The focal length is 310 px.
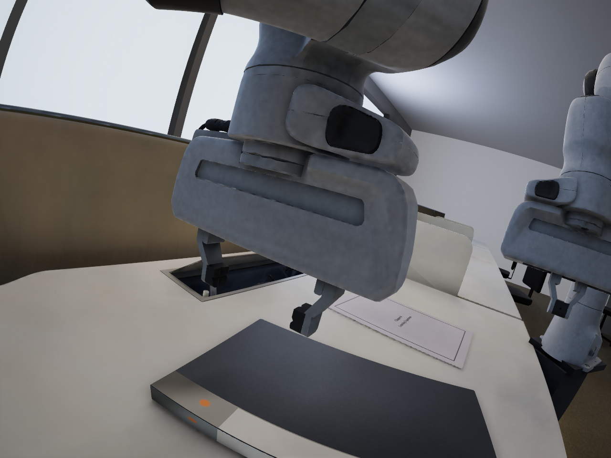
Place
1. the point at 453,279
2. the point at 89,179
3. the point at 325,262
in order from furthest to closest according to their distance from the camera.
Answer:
the point at 453,279
the point at 89,179
the point at 325,262

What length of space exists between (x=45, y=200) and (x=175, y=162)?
0.949ft

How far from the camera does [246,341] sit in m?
0.390

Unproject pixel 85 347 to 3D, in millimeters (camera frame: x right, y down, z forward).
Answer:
(-258, 138, 276)

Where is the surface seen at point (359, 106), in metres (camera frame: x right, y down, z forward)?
(0.029, -0.065, 0.153)

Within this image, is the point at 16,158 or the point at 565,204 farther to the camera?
the point at 16,158

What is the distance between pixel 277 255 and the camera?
19.8cm

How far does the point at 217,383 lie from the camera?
11.10 inches

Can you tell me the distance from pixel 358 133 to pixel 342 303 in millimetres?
527

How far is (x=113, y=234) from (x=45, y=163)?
0.653 feet

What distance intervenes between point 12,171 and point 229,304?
1.453ft

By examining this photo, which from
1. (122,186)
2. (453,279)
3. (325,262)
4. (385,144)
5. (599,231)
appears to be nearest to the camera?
(385,144)

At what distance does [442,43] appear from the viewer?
0.350ft

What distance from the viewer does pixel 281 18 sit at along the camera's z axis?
109mm

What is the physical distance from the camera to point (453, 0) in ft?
0.290

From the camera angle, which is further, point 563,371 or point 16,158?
point 563,371

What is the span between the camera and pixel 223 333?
1.351ft

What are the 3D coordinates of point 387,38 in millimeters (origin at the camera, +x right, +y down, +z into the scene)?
(35, -81, 110)

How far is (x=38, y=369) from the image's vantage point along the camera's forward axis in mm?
207

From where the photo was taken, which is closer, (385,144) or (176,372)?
(385,144)

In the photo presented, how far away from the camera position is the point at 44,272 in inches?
15.11

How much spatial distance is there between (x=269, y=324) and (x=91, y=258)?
14.53 inches

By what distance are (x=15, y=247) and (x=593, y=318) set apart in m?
1.161
